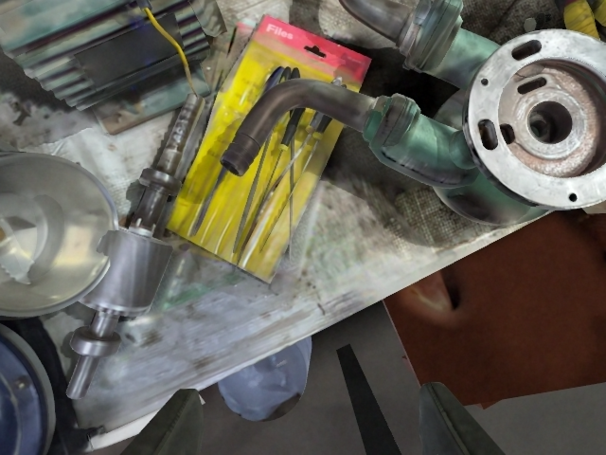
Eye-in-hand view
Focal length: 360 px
I want to know how far the steel mixer jar at (17, 242) is from the steel motor rotor at (133, 284).
A) 3.7 inches B) 2.3 inches
A)

checking depth order, the spot at (474, 140) or the steel motor rotor at (133, 284) nearer the camera?
A) the steel motor rotor at (133, 284) B) the spot at (474, 140)
B)

How far does the spot at (98, 257) lie from the point of view of this shot?
A) 10.3 inches B) 5.7 inches
A)

What's the distance to the green pump housing at (532, 114) from the camera position?
A) 9.9 inches B) 18.7 inches
A)

does the spot at (446, 149) sit closer to the lens than the spot at (471, 210) does
A) Yes B) No
A)

how far away is the steel mixer jar at (17, 242) from the camera in this shot
A) 19.9 inches B) 37.5 inches C) 10.6 inches D) 70.5 inches
C)

Estimate the distance that separates the spot at (471, 210) and the spot at (98, 257).
A) 20.1 inches B) 6.3 inches C) 11.2 inches
C)

Estimate the real-world distance between the green pump housing at (532, 114) and the spot at (474, 140).
A) 1.2 inches B) 4.9 inches C) 2.4 inches D) 0.6 inches
C)

